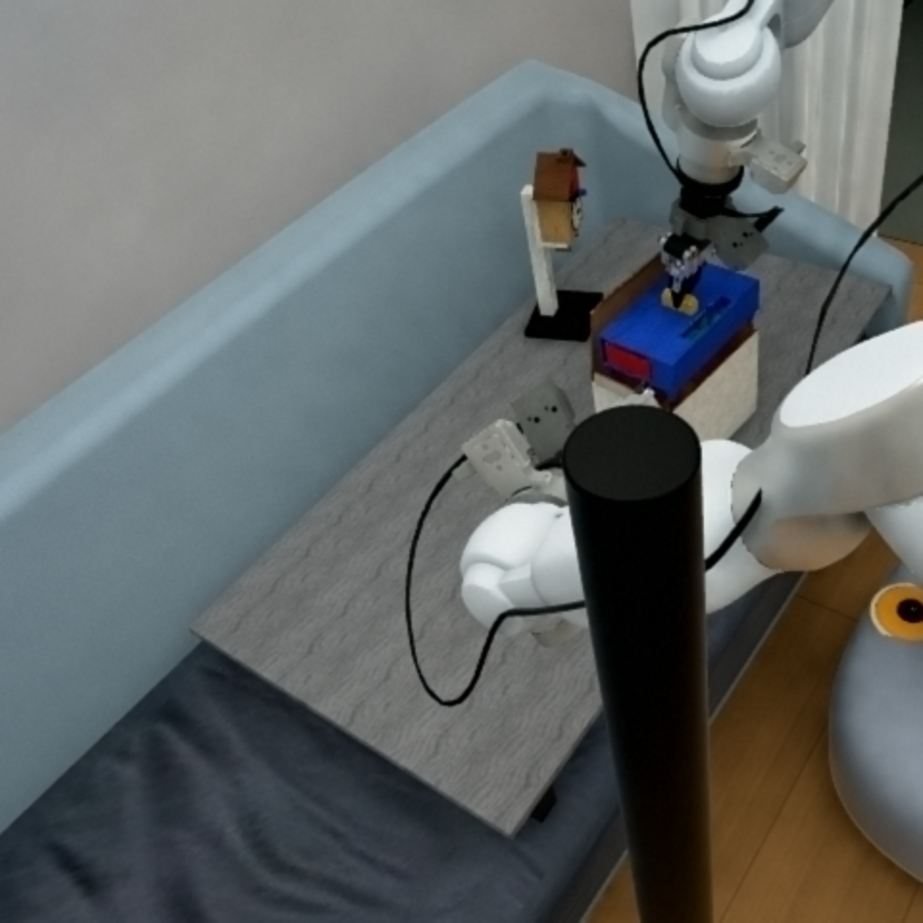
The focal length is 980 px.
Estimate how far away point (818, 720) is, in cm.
163.3
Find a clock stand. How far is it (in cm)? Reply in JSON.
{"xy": [562, 314], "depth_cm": 153.2}
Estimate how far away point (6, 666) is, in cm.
116.3
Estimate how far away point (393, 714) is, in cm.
108.9
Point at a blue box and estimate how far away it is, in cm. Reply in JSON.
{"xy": [681, 356], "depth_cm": 109.6}
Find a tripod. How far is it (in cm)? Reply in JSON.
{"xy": [641, 633], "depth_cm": 21.5}
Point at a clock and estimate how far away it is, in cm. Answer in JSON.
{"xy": [558, 177], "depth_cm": 133.3}
